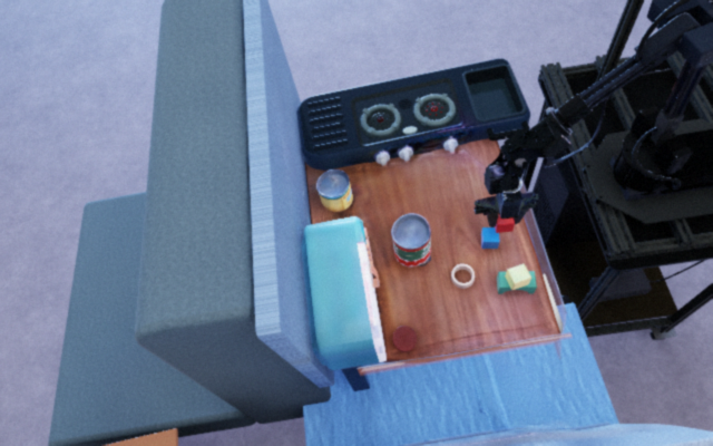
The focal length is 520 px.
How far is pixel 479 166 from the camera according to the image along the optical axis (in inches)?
41.00

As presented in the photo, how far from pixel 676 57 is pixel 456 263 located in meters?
0.683

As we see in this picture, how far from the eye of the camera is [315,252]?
0.820m

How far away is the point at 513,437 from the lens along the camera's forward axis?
0.892 meters

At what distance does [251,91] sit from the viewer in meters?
0.784

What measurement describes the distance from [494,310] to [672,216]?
35.7cm

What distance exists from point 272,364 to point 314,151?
1.454 feet

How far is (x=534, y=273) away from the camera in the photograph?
887 millimetres

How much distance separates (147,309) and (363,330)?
0.295 metres

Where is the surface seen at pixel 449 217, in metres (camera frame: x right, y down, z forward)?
(0.178, -0.010, 0.993)

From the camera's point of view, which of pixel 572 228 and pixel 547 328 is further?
pixel 572 228

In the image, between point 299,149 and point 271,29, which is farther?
point 299,149

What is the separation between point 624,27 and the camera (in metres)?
0.963

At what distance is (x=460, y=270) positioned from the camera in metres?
0.939

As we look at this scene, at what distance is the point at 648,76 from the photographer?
113.9cm

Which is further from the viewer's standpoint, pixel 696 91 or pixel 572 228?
pixel 572 228

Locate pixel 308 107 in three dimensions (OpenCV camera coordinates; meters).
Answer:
(-0.104, -0.248, 1.115)
